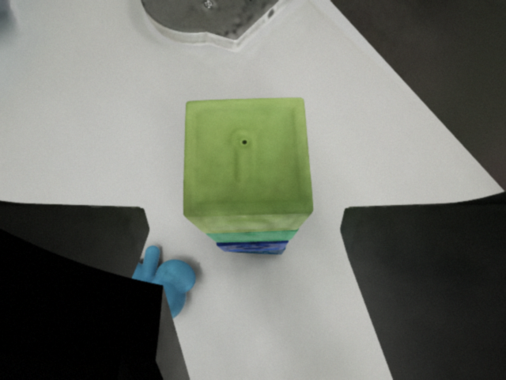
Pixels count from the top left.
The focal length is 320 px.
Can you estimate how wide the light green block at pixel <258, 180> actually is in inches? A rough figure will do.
About 2 inches.

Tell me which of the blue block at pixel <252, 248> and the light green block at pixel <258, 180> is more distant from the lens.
The blue block.

